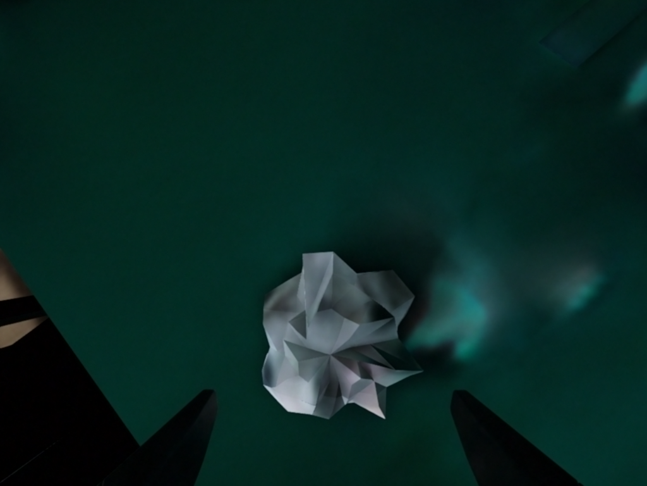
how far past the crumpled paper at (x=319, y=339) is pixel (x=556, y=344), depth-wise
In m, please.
0.043 meters

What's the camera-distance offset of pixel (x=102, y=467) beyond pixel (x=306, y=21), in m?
0.576 meters

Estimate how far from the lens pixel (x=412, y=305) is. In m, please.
0.155 meters

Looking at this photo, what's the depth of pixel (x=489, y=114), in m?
0.157 meters

